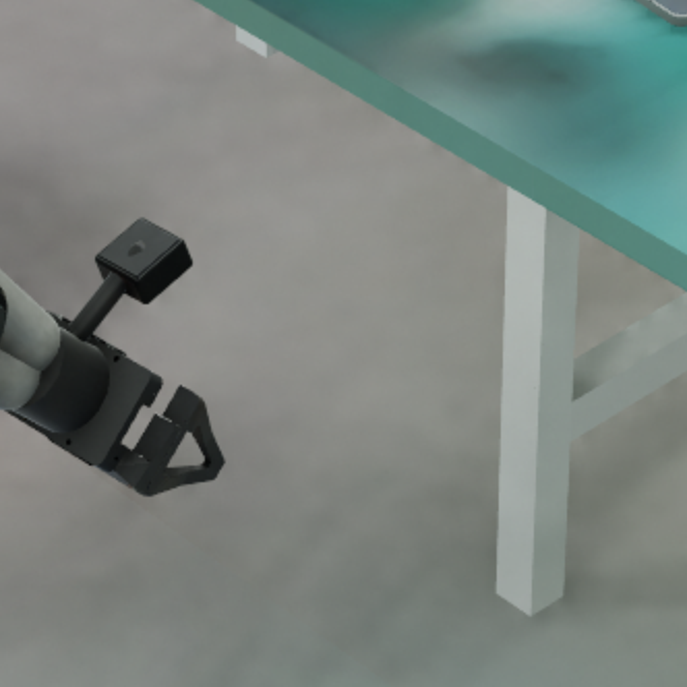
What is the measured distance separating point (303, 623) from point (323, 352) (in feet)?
1.192

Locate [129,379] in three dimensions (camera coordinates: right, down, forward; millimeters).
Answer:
(-126, 21, 2201)

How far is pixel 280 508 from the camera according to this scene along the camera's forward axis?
3.140 m

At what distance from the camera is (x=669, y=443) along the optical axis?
10.520ft

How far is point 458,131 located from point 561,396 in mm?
631

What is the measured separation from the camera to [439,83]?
2344 mm

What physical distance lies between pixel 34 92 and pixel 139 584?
74.6cm

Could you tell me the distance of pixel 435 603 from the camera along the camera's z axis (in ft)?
9.979

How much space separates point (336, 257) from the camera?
11.241 ft

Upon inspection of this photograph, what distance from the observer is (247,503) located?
3.144 metres

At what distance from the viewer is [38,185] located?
3.521m

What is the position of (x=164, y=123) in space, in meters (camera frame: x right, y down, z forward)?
(-0.172, -0.212, 3.604)

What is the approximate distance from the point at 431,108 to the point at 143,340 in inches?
40.86

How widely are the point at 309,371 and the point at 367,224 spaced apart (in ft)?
0.753

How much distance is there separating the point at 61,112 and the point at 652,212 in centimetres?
146.7

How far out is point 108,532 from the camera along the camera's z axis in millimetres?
3115

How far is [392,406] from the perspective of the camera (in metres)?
3.249

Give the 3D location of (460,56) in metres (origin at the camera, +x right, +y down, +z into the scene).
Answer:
(0.074, -0.182, 2.369)
